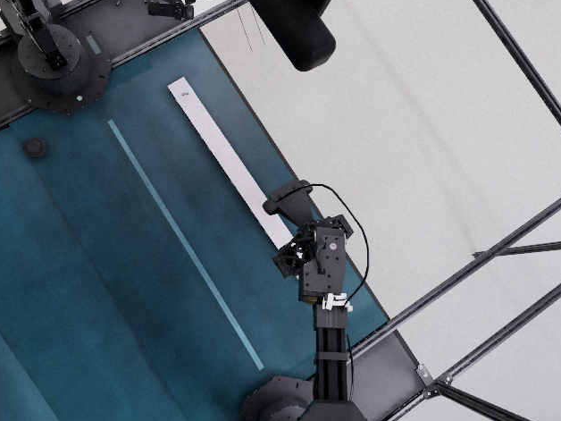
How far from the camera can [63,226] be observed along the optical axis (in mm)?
1055

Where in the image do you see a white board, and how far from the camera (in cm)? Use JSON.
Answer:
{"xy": [203, 116], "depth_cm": 111.5}

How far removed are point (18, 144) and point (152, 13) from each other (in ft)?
1.358

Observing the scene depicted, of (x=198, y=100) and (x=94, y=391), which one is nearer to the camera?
(x=94, y=391)

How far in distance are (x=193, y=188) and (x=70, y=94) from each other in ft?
1.111

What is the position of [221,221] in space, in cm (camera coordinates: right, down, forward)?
(-13.3, 2.4, 109.8)

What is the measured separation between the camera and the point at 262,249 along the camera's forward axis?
1.100m

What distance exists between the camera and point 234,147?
1.128m

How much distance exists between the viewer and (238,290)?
3.542 feet

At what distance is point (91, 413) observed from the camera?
3.298 ft

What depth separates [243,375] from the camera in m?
1.053

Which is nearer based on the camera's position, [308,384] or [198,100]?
[308,384]

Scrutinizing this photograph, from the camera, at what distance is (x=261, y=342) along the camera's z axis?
106.8cm

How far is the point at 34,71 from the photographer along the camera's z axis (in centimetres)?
99.3

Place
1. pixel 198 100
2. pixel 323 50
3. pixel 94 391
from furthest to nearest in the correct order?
pixel 198 100
pixel 94 391
pixel 323 50

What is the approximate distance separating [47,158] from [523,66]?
1.178 m

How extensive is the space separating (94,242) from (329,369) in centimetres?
63.1

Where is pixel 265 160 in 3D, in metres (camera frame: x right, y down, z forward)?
(-0.035, -0.117, 1.133)
